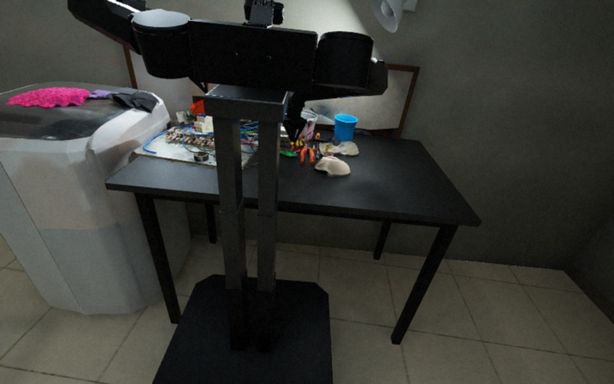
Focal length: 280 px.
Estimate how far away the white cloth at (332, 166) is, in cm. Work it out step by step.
Physical size ≈ 13.0 cm
Endpoints: (318, 161), (350, 173)
Apparent size = sqrt((350 - 318)^2 + (173 - 161)^2) = 34 px
Distance from the camera = focal length * physical size / apparent size = 280 * 13.0 / 34 = 107.1 cm
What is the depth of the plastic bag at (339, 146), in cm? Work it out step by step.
Physical size ≈ 17.3 cm
Endpoints: (319, 145), (357, 147)
Apparent size = sqrt((357 - 319)^2 + (147 - 145)^2) = 38 px
Distance from the camera = focal length * physical size / apparent size = 280 * 17.3 / 38 = 127.5 cm
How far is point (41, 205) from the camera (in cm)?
99.4
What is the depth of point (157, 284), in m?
1.38
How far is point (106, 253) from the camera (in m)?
1.14
